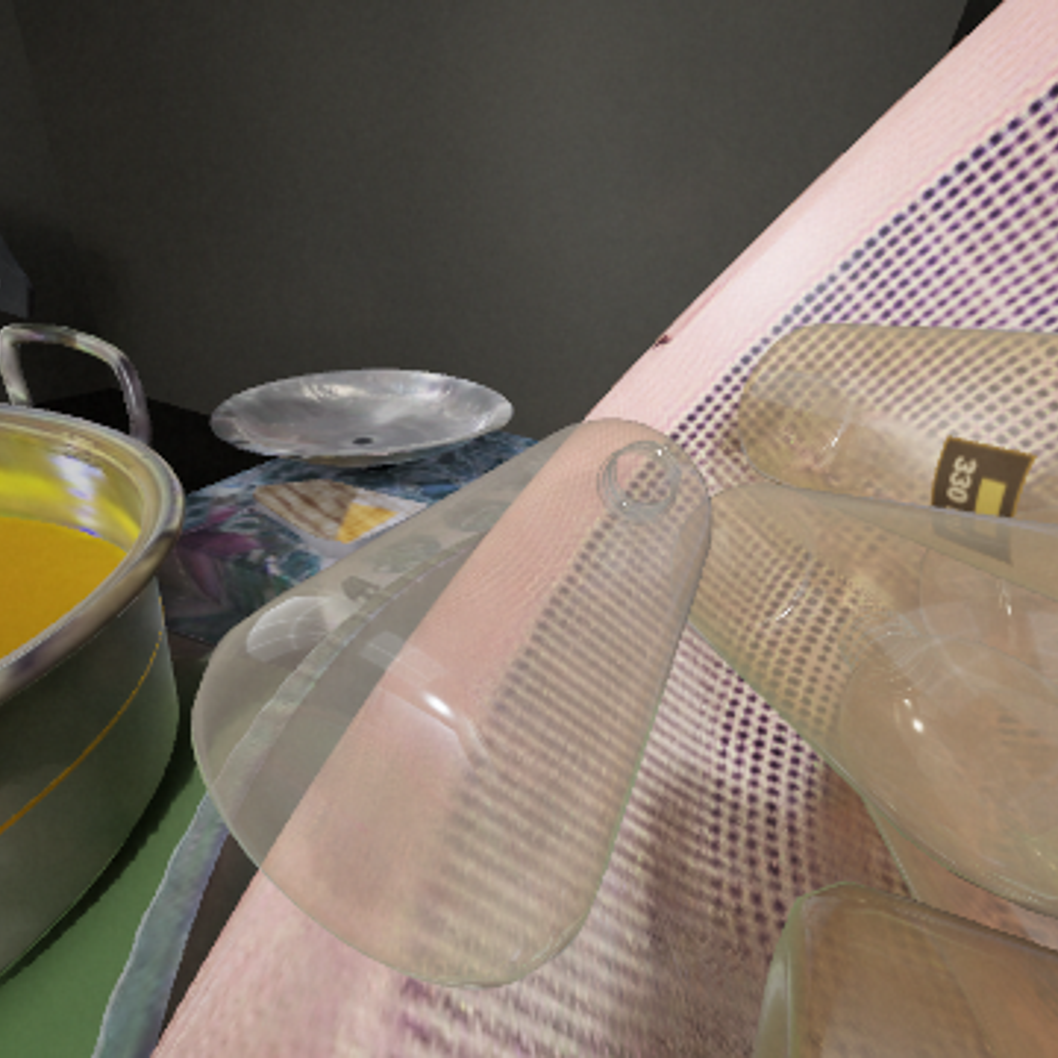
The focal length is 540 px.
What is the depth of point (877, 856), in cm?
17.6
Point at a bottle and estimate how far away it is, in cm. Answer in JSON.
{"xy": [1003, 700], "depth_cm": 7.2}
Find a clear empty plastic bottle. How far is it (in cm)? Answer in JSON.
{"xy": [368, 730], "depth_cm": 5.7}
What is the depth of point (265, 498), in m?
0.426
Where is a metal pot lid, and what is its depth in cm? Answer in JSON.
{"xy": [433, 415], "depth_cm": 58.6}
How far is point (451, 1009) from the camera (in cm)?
8.9
